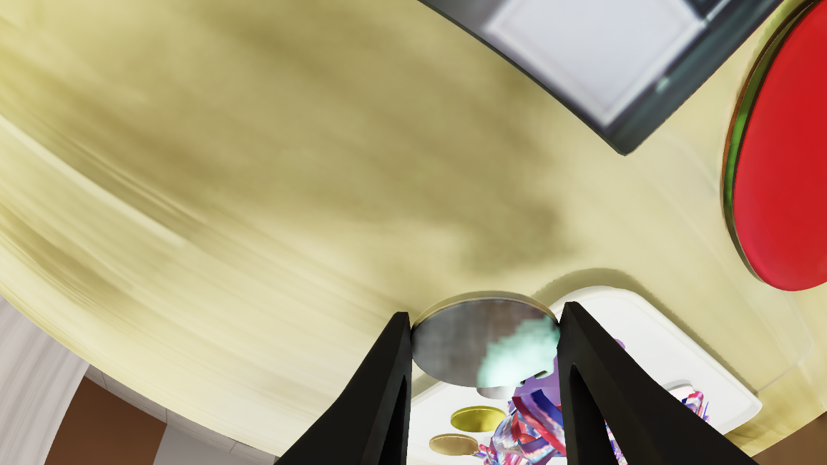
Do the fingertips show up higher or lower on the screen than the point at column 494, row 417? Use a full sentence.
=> In the photo, the fingertips appear higher than the point at column 494, row 417.
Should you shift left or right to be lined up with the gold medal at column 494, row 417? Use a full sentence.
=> Compared with the jaws, the gold medal at column 494, row 417 is off to the right.
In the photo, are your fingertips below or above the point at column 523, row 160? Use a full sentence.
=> The fingertips appear below the point at column 523, row 160 in the photo.
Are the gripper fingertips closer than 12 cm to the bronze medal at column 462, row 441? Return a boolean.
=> false
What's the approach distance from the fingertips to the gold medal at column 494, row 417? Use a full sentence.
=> Only counting the approach direction, the gold medal at column 494, row 417 is forward of the fingertip plane by 5.4 cm.
